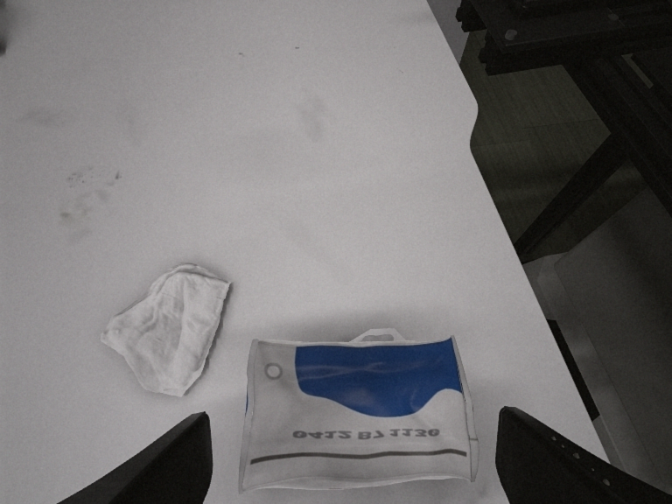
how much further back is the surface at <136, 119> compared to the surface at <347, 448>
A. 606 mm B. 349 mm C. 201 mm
C. 201 mm

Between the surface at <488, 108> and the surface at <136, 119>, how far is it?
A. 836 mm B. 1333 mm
B. 1333 mm

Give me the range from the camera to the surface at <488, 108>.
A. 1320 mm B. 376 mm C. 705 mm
A. 1320 mm

